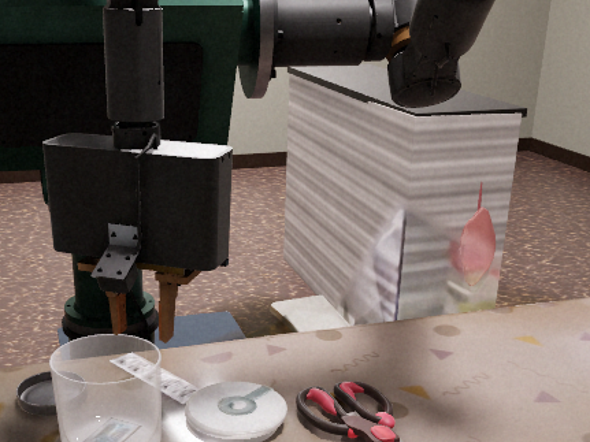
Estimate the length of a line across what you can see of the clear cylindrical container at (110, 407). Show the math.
Actual span: about 9.3 cm
Edges: (55, 402), (161, 402)
Span in pixels = 161 - 55 = 106 px
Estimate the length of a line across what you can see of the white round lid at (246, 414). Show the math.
Actual span: about 9.7 cm
Edges: (184, 414), (285, 414)
Span in pixels = 285 - 184 = 101 px
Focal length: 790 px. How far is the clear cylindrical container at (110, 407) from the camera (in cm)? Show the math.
Distance from the camera = focal length * actual span / span in pixels = 790 * 9.3 / 106 = 69.3 cm
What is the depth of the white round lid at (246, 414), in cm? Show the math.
Distance from the camera = focal length * actual span / span in pixels = 790 * 9.7 / 101 = 75.9 cm
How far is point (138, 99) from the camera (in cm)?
57.2
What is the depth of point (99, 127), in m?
0.935
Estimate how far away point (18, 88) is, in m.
0.868
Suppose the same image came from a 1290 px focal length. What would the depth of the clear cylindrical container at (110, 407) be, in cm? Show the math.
Distance from the camera = focal length * actual span / span in pixels = 1290 * 9.3 / 106 = 113.2 cm
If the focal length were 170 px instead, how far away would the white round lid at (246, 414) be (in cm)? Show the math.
Distance from the camera = focal length * actual span / span in pixels = 170 * 9.7 / 101 = 16.3 cm
